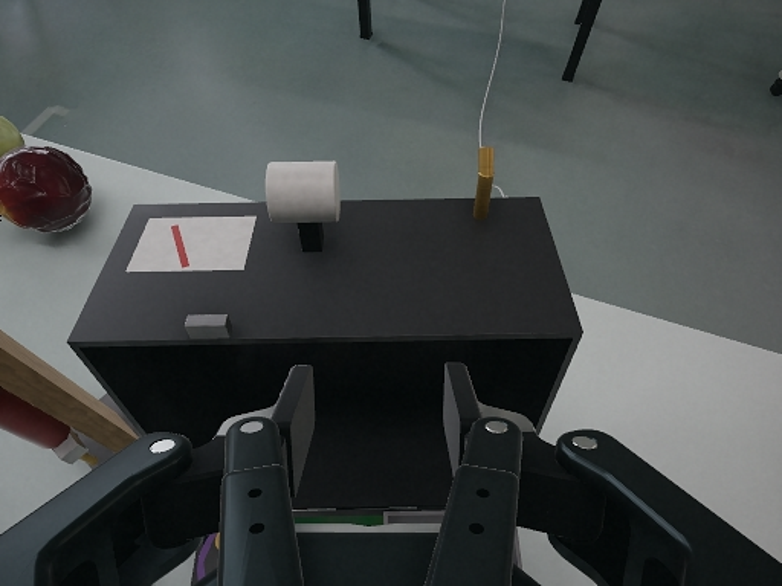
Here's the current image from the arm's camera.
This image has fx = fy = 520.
In the gripper's own frame, what is the left/right and up/down move toward the dark red pomegranate at (63,191)?
=> Left: 10.6 inches, up: 1.4 inches.
Does the TCP fall short of the dark red pomegranate at (63,191) after 6 inches along its heading?
=> Yes.
how far sideways is the spot at pixel (727,507) from the tool tip
=> Right: 9.1 inches.
